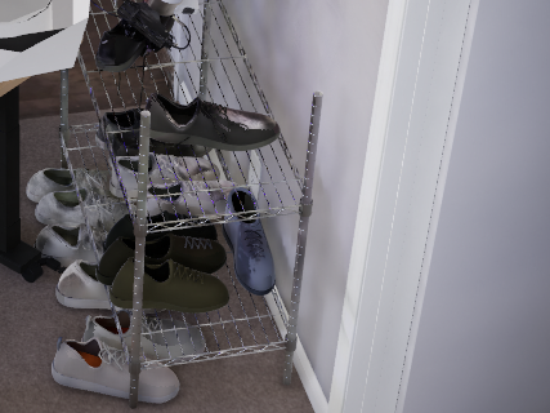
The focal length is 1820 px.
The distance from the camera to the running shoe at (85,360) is 4.4 meters.
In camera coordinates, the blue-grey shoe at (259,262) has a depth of 4.5 meters.
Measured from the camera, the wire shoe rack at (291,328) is 4.3 meters away.
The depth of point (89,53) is 5.5 meters.
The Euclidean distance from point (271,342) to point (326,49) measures 0.9 meters.
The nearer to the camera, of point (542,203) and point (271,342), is point (542,203).
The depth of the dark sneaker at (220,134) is 4.2 meters.
